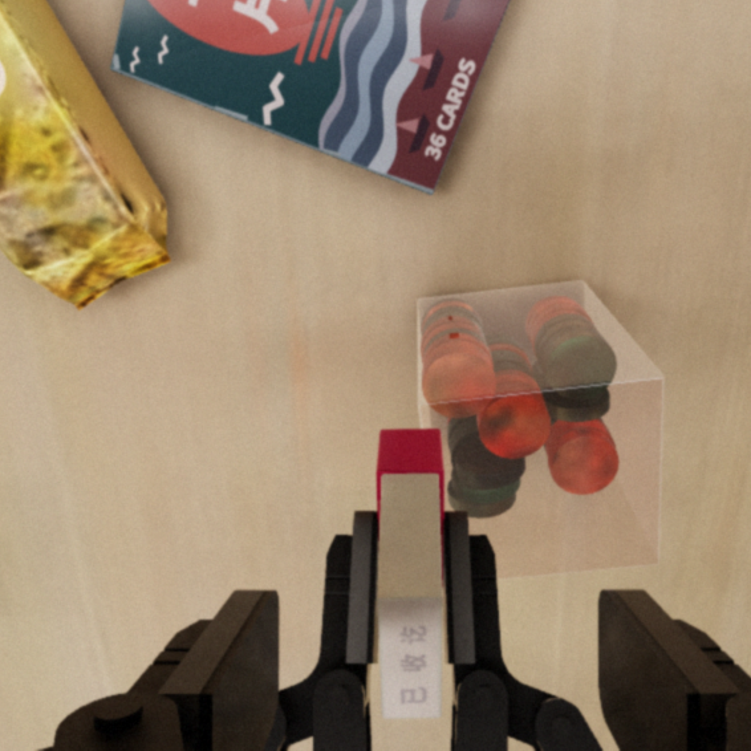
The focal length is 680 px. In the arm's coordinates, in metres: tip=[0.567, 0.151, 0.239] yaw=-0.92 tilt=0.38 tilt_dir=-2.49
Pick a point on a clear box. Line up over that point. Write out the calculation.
Clear box: pixel (530, 470)
Where the gripper would land: (421, 269)
Gap right in the picture: about 0.038 m
Gap up in the picture: about -0.041 m
Picture right, in the arm's axes = (cos(yaw), sin(yaw)) = (cos(-0.92), sin(-0.92)) = (0.606, -0.796)
Picture up, in the arm's axes = (-sin(yaw), cos(yaw)) = (0.796, 0.606)
Move = gap right * picture right + gap up * picture up = 0.038 * (0.606, -0.796) + (-0.041) * (0.796, 0.606) = (-0.010, -0.055) m
Target = tip + move = (0.567, 0.151) + (-0.010, -0.055) = (0.557, 0.096) m
Length of the move = sqrt((-0.010)^2 + (-0.055)^2) = 0.056 m
Already lined up (within 0.02 m)? 0.056 >= 0.02, so no
